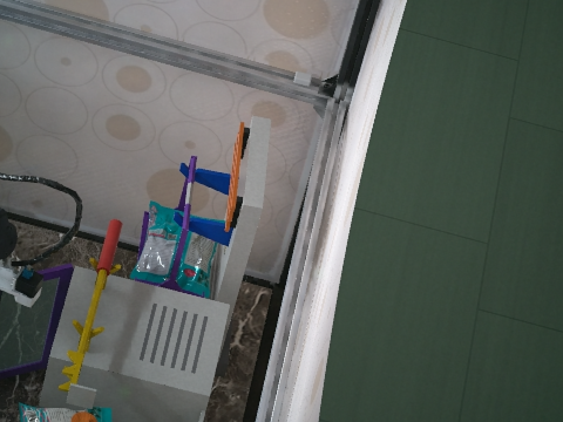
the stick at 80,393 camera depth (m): 4.00
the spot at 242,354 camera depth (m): 4.51
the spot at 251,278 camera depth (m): 4.66
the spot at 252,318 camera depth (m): 4.57
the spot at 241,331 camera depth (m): 4.55
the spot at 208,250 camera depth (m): 4.40
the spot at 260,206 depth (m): 4.19
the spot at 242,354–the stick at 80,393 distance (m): 0.56
